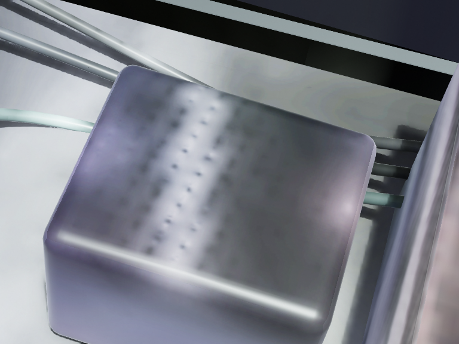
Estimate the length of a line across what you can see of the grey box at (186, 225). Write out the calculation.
Real span ≈ 9.3 cm
Edges: (63, 189), (344, 273)
Span in the image = sqrt((344 - 63)^2 + (273 - 189)^2) = 293 px
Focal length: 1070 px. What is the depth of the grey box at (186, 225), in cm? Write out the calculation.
Depth = focal length * real span / span in the image = 1070 * 9.3 / 293 = 34.0 cm
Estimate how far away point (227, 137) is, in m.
0.360
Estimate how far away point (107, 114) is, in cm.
36.0
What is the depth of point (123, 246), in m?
0.332
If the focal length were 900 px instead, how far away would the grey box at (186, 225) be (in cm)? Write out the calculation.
Depth = focal length * real span / span in the image = 900 * 9.3 / 293 = 28.6 cm
